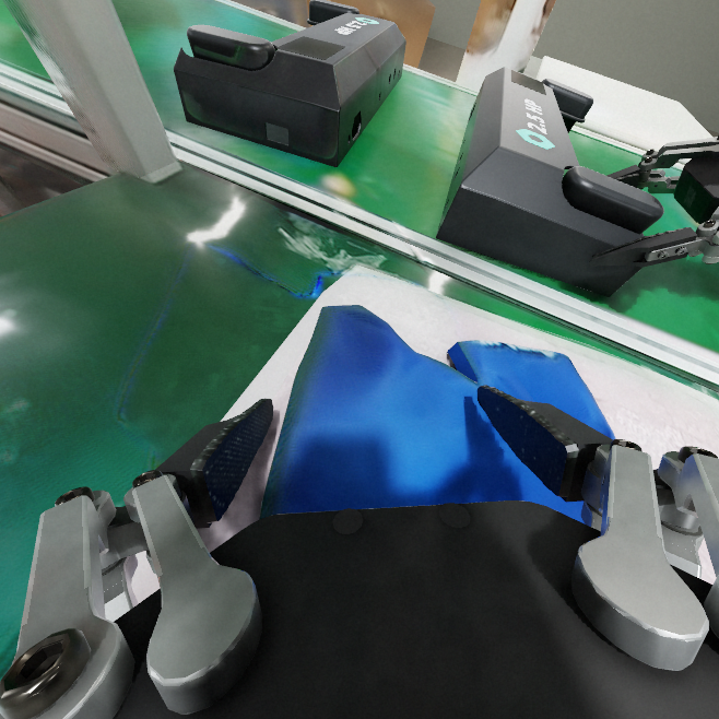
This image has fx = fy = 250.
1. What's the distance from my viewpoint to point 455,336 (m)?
0.186 meters
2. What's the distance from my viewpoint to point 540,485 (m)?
0.117 meters
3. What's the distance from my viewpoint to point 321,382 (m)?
0.131 meters
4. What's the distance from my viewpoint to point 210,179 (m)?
0.274 meters
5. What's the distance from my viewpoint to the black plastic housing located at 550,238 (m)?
0.243 meters
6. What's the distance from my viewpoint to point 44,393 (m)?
0.143 meters
